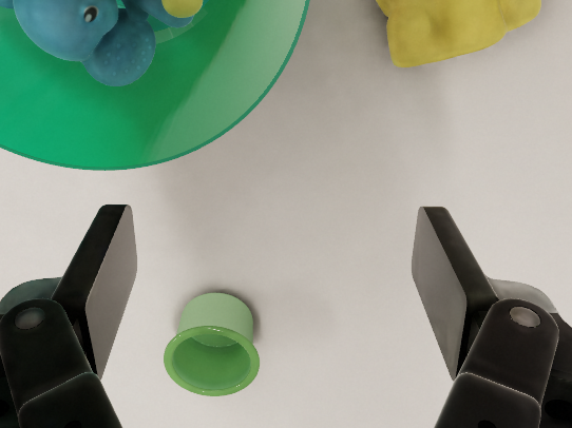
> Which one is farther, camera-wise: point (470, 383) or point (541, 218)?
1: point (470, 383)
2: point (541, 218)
2
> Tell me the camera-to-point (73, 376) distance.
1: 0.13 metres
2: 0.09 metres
2
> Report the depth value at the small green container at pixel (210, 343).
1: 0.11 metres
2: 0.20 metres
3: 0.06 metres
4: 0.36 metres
4
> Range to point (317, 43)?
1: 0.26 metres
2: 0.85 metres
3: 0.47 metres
1
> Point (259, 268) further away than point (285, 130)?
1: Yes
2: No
1
